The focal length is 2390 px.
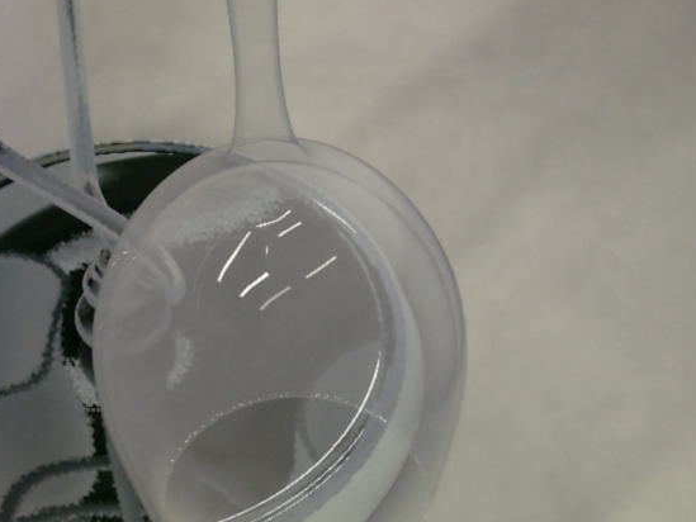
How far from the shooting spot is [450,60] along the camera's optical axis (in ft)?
2.310

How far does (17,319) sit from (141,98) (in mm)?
108

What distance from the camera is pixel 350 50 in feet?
2.320

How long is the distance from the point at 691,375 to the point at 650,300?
1.07 inches

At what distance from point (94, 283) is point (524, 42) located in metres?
0.182

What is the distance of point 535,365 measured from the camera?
62.6cm

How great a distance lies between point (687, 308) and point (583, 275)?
3.0cm

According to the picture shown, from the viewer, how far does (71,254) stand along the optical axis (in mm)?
625

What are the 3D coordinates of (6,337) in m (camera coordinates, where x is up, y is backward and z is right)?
(-0.019, -0.606, -0.086)

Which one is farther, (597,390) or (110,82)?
(110,82)

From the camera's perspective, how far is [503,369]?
62.5 cm

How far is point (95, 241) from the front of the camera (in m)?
0.627

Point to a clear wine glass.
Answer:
(233, 381)

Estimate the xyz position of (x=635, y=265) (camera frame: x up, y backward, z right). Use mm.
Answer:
(-1, -649, 78)

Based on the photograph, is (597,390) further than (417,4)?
No

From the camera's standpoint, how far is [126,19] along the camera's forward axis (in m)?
0.717

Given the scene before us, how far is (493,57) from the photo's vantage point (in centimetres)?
70.5
